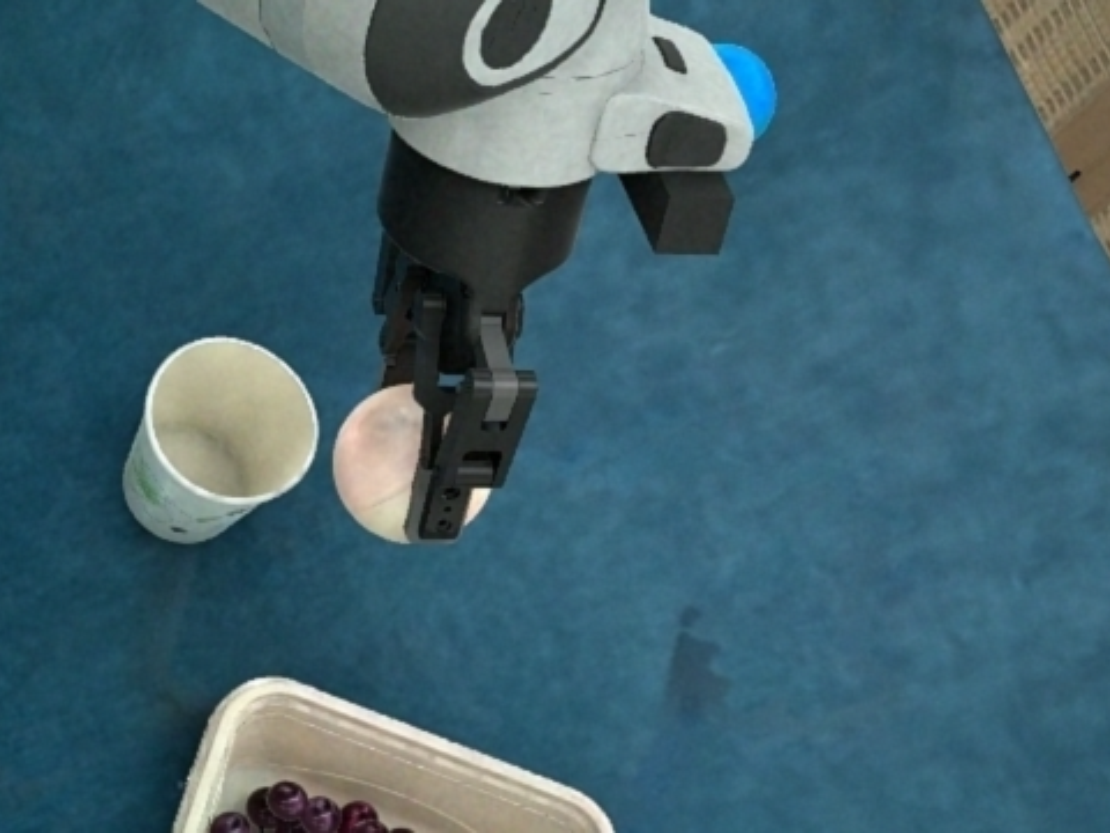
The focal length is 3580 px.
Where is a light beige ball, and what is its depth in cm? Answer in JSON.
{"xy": [389, 426], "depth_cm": 135.8}
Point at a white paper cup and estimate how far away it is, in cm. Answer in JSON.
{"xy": [262, 433], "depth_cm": 152.7}
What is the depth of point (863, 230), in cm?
171.8
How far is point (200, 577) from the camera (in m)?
1.532
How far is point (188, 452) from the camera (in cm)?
154.6
